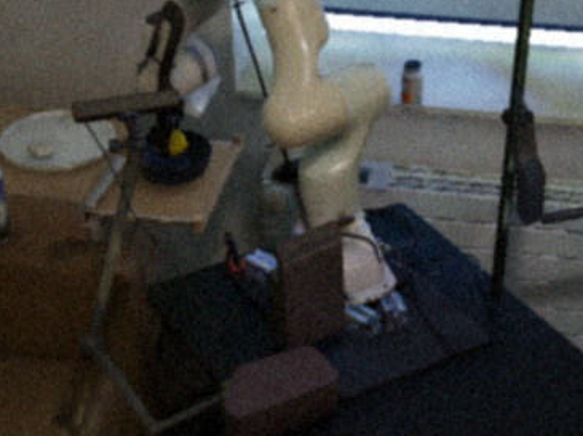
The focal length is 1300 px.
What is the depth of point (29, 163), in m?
2.913
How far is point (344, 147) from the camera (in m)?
2.316
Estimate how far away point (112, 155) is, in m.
2.974
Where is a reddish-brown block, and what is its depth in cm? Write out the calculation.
Pixel: (307, 395)
Endpoints: (225, 414), (338, 372)
Size in pixels = sqrt((338 - 225)^2 + (414 - 372)^2) = 121 px
True size: about 20.8 cm
Distance from the camera = focal length * true size / size in pixels = 1300 * 20.8 / 121 = 223.5 cm
